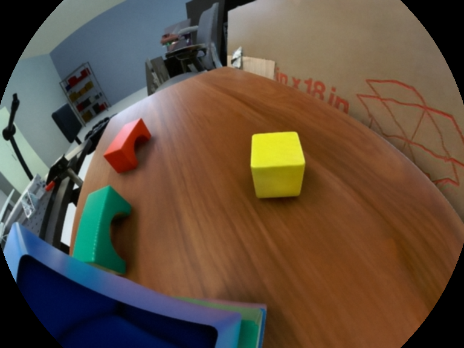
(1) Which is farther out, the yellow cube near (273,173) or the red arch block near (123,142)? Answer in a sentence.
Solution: When the yellow cube near (273,173) and the red arch block near (123,142) are compared by camera distance, the farther is the red arch block.
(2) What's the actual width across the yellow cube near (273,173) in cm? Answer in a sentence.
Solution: Width-wise, the yellow cube near (273,173) comes in at 2.8 cm.
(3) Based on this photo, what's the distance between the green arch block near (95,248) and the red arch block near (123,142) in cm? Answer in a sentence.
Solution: Taking depth into account, the green arch block near (95,248) and the red arch block near (123,142) are 11.0 cm apart.
